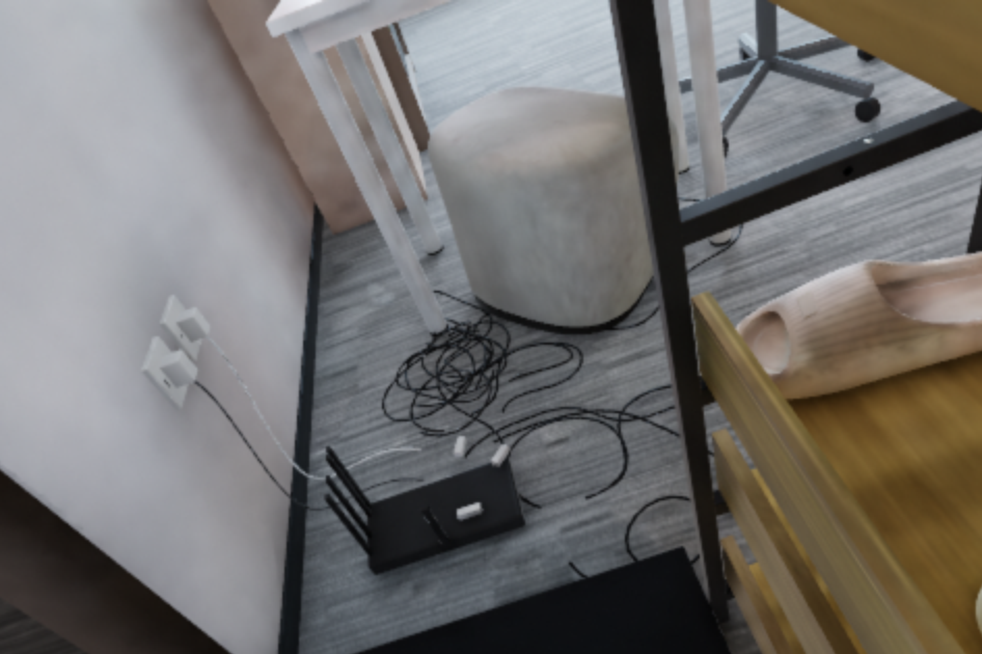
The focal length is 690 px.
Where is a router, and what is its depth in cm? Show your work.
Pixel: (491, 513)
Edges: (334, 510), (522, 508)
Size in pixels = √((522 - 334)² + (510 - 508)²) = 188 px
Physical size ≈ 31.5 cm
Distance from the camera = focal length × physical size / size in pixels = 690 × 31.5 / 188 = 115.6 cm
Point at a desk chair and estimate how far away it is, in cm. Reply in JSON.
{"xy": [760, 57], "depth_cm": 187.7}
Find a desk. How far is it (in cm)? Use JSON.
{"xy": [304, 23], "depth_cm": 116.5}
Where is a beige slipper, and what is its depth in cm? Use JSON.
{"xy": [912, 310], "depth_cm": 59.2}
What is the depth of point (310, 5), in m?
1.15
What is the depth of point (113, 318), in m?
0.97
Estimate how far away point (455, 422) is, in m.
1.43
